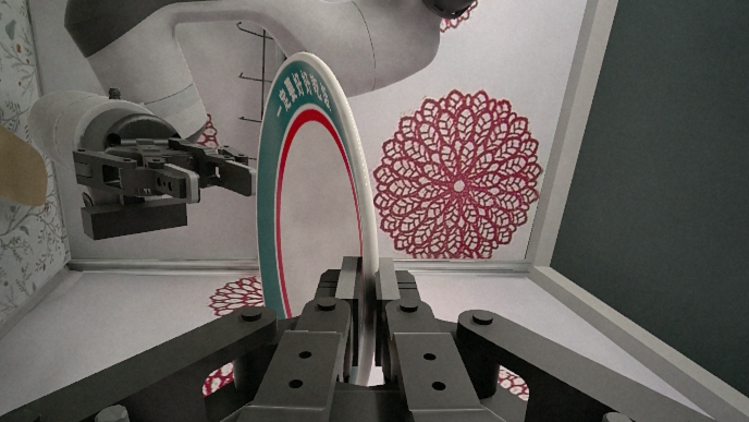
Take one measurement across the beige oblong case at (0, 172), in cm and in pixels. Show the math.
Physical size ≈ 9.7 cm
Opposite edges: (0, 124), (0, 203)
Apparent size = 203 − 124 = 79 px
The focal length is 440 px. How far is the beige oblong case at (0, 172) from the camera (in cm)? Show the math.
Depth = focal length × physical size ÷ apparent size = 440 × 9.7 ÷ 79 = 54.0 cm
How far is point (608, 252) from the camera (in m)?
0.847
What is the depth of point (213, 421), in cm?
10.2
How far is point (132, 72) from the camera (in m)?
0.460
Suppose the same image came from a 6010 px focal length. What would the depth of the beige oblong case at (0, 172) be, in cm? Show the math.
Depth = focal length × physical size ÷ apparent size = 6010 × 9.7 ÷ 79 = 737.9 cm
